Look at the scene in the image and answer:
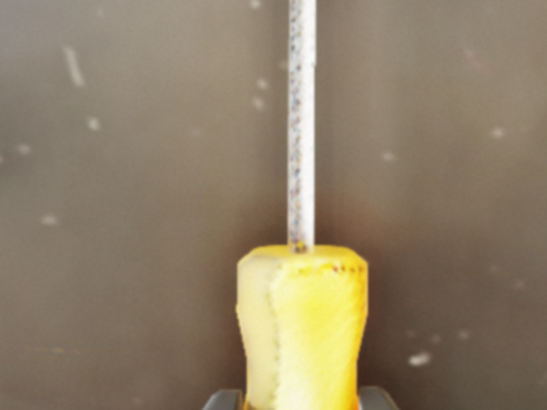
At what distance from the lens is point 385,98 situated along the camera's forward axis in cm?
11.5

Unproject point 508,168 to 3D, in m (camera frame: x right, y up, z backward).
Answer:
(0.032, 0.005, -0.115)

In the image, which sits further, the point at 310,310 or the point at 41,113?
the point at 41,113

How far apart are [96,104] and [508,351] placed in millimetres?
67

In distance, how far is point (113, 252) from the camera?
0.393 feet

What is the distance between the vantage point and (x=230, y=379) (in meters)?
0.122

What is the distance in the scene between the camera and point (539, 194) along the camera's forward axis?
0.116 meters

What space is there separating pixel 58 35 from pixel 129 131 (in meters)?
0.016

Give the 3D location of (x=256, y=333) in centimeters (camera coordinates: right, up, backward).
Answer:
(-0.2, -1.4, -9.6)

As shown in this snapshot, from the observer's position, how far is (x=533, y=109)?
11.4 centimetres

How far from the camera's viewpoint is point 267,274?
0.095 metres

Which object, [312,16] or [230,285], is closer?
[312,16]

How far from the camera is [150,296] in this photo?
12.1cm

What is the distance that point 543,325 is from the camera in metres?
0.118
